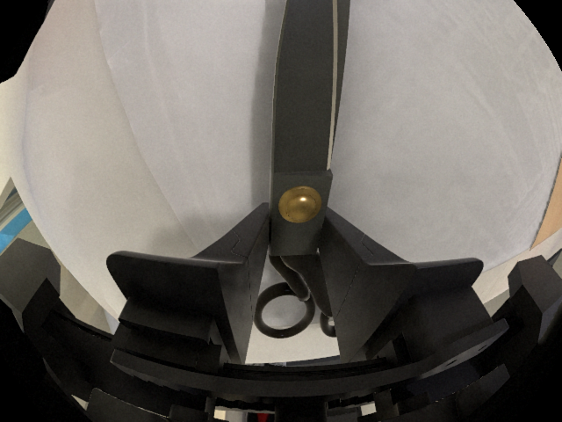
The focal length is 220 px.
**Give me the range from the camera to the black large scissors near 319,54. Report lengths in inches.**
The black large scissors near 319,54 sits about 2.2 inches away.

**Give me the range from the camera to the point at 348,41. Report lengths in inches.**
The point at 348,41 sits about 2.8 inches away.

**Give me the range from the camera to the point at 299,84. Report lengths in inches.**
The point at 299,84 sits about 2.4 inches away.

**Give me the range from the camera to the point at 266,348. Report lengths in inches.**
The point at 266,348 sits about 9.4 inches away.

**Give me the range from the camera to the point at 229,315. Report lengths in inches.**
The point at 229,315 sits about 1.8 inches away.

